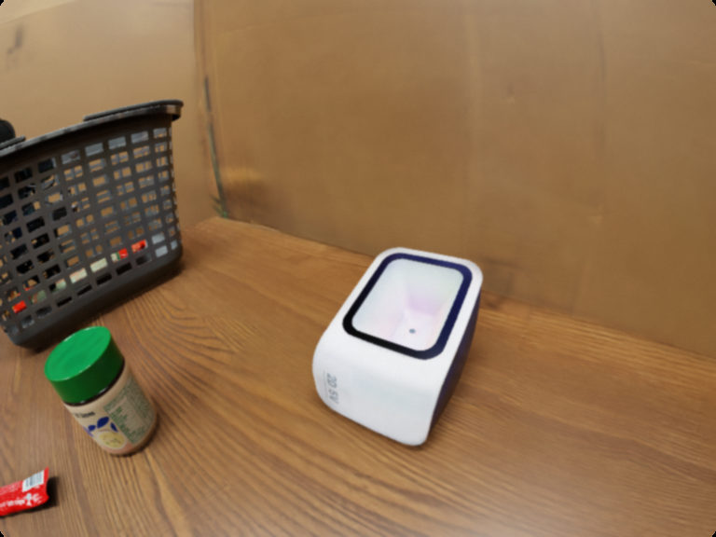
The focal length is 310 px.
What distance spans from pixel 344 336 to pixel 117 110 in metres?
0.403

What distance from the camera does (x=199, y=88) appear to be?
635mm

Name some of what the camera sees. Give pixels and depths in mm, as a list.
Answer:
- grey plastic basket (105,140): 287 mm
- white barcode scanner (424,319): 236 mm
- jar (122,419): 154 mm

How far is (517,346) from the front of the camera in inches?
10.11

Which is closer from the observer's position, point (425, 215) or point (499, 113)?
point (499, 113)

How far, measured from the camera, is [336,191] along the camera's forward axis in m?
0.468

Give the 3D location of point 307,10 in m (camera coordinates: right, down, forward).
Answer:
(-0.079, -0.400, 0.353)

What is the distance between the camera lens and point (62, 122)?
412mm

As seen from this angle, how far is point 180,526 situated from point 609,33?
50.5cm

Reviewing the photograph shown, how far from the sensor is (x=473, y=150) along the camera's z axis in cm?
29.8

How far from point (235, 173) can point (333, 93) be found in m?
0.362

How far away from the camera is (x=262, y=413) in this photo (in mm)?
212

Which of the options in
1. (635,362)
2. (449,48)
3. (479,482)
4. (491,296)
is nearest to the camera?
(479,482)

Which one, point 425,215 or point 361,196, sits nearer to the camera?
point 425,215

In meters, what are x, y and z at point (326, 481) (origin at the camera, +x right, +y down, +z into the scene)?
(-0.020, 0.134, 0.160)

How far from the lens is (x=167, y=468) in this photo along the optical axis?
158 millimetres

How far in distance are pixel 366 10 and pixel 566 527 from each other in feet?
1.747

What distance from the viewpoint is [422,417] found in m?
0.159
